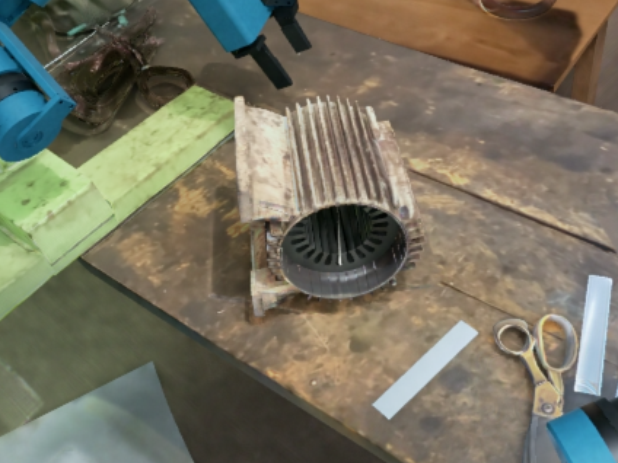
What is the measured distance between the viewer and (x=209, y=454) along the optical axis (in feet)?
5.670

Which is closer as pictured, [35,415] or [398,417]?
[398,417]

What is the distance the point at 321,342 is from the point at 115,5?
0.799 meters

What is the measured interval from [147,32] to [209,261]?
518 mm

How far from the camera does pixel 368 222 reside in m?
0.781

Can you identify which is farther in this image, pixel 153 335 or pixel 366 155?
pixel 153 335

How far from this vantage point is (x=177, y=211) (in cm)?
94.8

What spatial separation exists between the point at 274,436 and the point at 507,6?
1.247 meters

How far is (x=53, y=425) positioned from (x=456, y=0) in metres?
1.562

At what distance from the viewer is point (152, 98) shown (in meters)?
1.073

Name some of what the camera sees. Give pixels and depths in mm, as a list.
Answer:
- scissors [545, 398]: 679 mm
- white strip [596, 344]: 717 mm
- finned metal housing [274, 168]: 728 mm

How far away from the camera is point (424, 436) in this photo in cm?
68.6

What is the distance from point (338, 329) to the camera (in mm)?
783

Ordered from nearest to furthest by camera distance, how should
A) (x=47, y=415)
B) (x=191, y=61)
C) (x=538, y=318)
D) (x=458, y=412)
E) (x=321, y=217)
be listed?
(x=458, y=412) → (x=538, y=318) → (x=321, y=217) → (x=191, y=61) → (x=47, y=415)

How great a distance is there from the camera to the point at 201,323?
0.819 meters

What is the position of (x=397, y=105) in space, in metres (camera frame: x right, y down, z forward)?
(0.126, -0.180, 1.017)

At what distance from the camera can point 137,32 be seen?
3.915 feet

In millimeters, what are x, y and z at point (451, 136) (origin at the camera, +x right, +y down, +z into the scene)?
(191, -128, 957)
